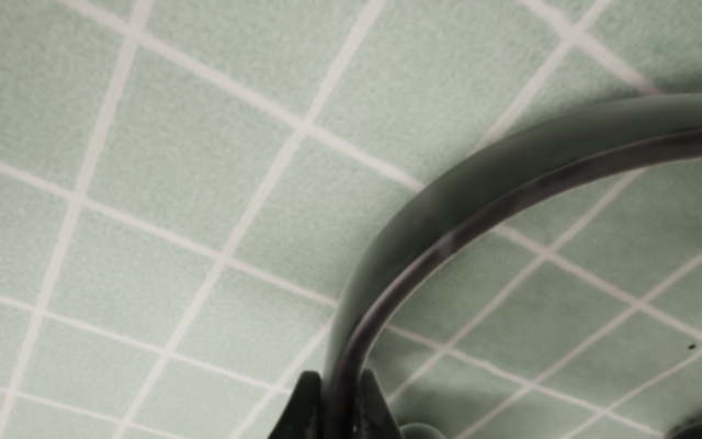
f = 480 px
Estimate the true distance between pixel column 513, row 382 and the black headphones @ column 530, row 182. [cm] Roughly is fine. Reply in plain English.
Answer: It comes to 11 cm.
What's the z-distance of the black headphones @ column 530, row 182 from the camera (cm)? Roughly is fine. Reply in plain English.
Answer: The depth is 9 cm.
nearer the camera? pixel column 677, row 48 or pixel column 398, row 358
Reply in plain English.
Answer: pixel column 677, row 48
